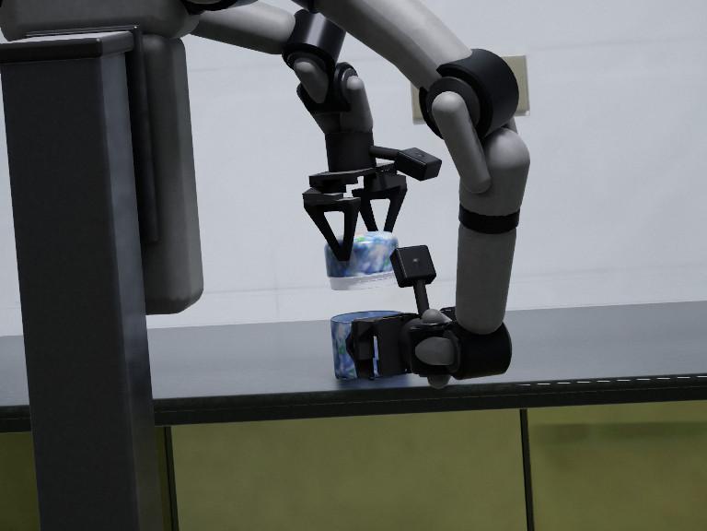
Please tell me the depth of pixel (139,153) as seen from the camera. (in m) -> Roughly 2.72 m
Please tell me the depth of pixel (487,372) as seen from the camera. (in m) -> Roughly 2.88 m
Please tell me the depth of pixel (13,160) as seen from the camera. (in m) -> Roughly 2.62 m
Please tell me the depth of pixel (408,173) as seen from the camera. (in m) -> Roughly 3.08 m
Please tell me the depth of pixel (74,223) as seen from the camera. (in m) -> Roughly 2.62 m
